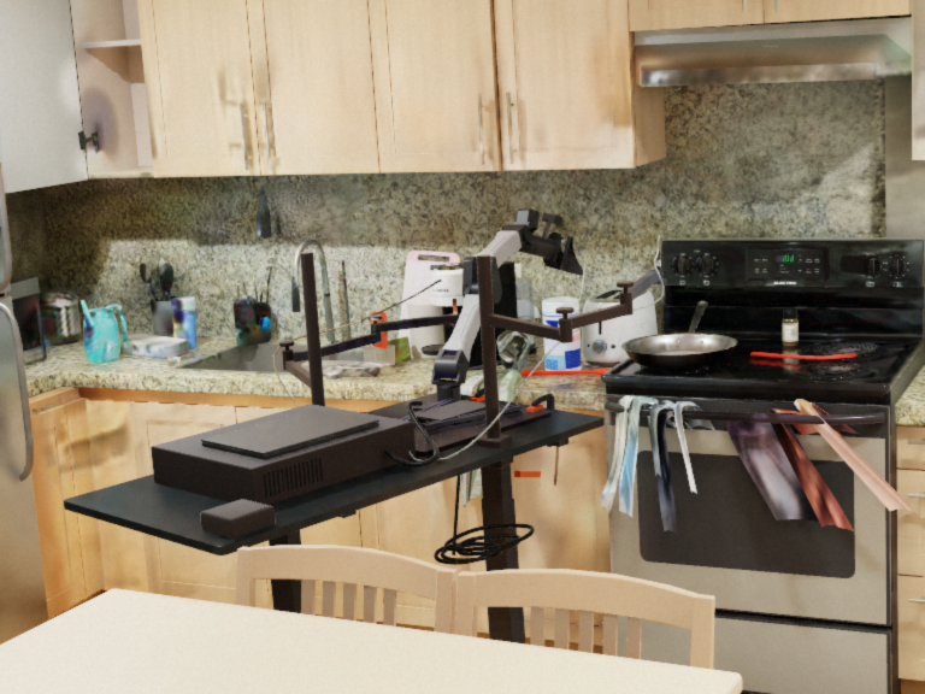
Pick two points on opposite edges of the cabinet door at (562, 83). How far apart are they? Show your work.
Physical span ~ 40.3 cm
Edge pixels: (498, 86), (632, 81)
Span in the image = sqrt((632 - 498)**2 + (86 - 81)**2) = 134 px
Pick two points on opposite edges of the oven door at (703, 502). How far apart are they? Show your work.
Physical span ~ 74.4 cm
Edge pixels: (602, 495), (891, 515)
Span in the image = sqrt((891 - 602)**2 + (515 - 495)**2) = 290 px
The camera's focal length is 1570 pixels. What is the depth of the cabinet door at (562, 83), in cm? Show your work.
Distance from the camera = focal length * physical span / span in the image = 1570 * 40.3 / 134 = 472.2 cm
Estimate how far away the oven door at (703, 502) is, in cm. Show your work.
Distance from the camera = focal length * physical span / span in the image = 1570 * 74.4 / 290 = 402.8 cm
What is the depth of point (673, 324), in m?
4.707
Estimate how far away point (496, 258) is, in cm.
428.1
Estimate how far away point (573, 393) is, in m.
4.319
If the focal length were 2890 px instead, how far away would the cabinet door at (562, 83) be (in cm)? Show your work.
Distance from the camera = focal length * physical span / span in the image = 2890 * 40.3 / 134 = 869.2 cm
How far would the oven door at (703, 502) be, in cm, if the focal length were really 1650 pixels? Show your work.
Distance from the camera = focal length * physical span / span in the image = 1650 * 74.4 / 290 = 423.3 cm
